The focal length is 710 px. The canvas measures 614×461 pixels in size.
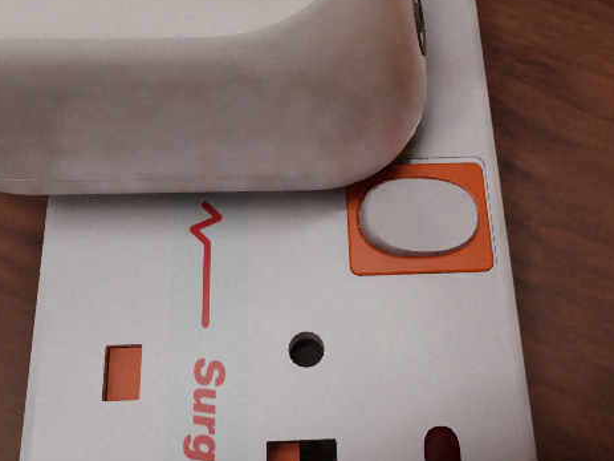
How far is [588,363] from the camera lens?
4.72 inches

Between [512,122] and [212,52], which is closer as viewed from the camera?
[212,52]

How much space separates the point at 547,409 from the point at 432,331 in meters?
0.041

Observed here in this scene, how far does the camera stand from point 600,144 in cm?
13.2

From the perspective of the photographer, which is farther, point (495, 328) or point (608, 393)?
point (608, 393)

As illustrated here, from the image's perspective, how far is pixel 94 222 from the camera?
96 millimetres

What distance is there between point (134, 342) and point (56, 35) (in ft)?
0.133

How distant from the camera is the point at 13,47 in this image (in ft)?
0.216

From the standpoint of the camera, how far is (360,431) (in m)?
0.087

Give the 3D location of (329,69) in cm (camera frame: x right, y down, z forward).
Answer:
(0.2, -1.6, 7.1)

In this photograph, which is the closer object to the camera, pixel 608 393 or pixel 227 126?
pixel 227 126

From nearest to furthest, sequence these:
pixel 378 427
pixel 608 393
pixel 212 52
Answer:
pixel 212 52 → pixel 378 427 → pixel 608 393

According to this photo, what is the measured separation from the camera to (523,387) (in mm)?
88

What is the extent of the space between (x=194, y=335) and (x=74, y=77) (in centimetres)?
3.7

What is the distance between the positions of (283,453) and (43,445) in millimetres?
29

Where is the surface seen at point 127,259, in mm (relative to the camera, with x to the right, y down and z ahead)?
(-23, 4, 94)

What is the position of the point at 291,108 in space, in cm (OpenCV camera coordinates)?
(-0.2, -1.3, 7.4)

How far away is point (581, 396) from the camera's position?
4.66 inches

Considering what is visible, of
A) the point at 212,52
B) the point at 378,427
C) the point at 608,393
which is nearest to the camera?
the point at 212,52

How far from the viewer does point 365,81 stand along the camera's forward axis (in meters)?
0.076

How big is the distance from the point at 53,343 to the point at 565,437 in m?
0.081

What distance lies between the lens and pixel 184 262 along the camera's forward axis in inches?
3.70

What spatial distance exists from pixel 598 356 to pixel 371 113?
2.66 inches
